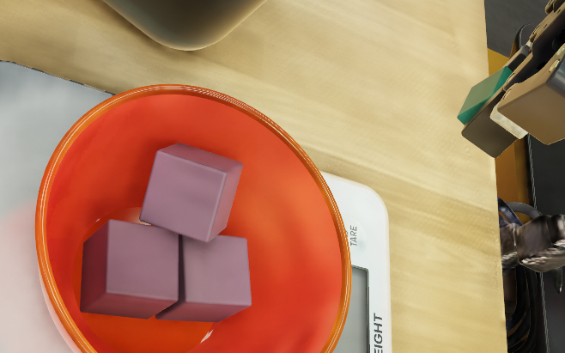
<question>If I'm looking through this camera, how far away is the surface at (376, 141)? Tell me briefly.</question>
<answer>Depth: 44.6 cm.</answer>
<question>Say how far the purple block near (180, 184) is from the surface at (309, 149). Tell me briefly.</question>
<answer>They're about 13.9 cm apart.</answer>
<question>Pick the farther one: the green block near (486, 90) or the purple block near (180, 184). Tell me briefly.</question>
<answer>The green block, it's more distant.</answer>
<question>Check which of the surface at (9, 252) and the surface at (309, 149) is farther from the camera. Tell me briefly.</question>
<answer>My answer is the surface at (309, 149).</answer>
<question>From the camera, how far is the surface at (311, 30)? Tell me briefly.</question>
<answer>The depth is 45.2 cm.</answer>
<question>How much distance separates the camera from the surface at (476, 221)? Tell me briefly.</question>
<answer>Estimated at 46.3 cm.</answer>
